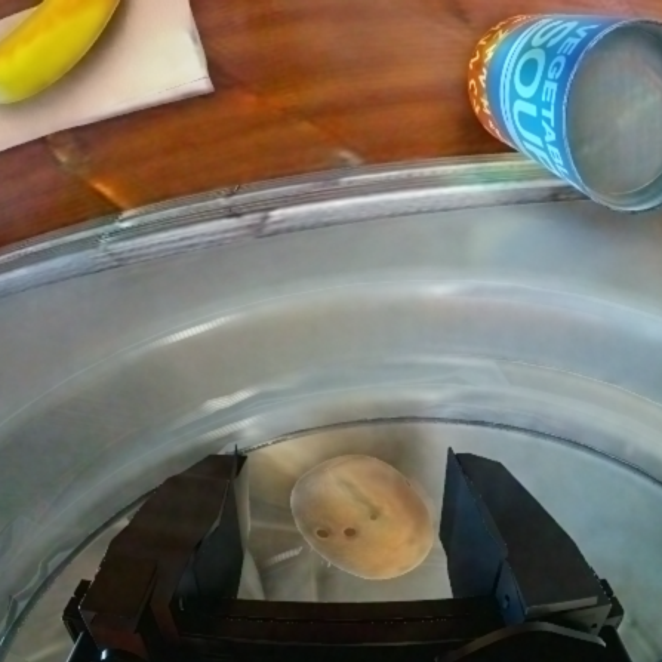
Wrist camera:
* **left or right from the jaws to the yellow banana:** Left.
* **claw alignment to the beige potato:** 2 millimetres to the left; 27 millimetres down.
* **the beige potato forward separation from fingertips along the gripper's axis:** 22 millimetres.
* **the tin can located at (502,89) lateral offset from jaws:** 57 millimetres to the right.
